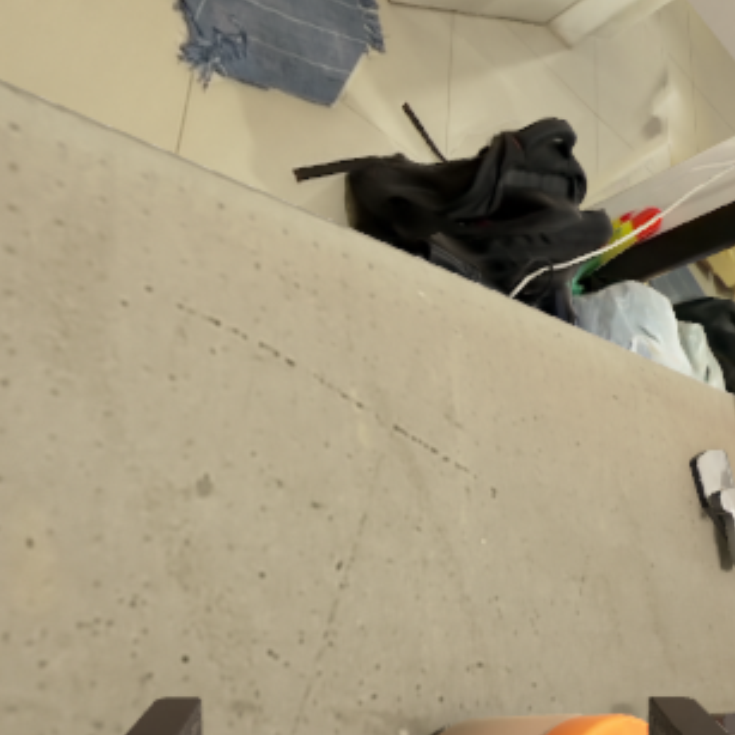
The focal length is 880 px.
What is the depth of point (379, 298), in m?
0.320
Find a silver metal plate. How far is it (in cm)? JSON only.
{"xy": [712, 482], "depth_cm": 47.0}
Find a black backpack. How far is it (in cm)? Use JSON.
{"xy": [511, 175], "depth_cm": 148.8}
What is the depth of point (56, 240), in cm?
23.3
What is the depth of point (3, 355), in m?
0.216
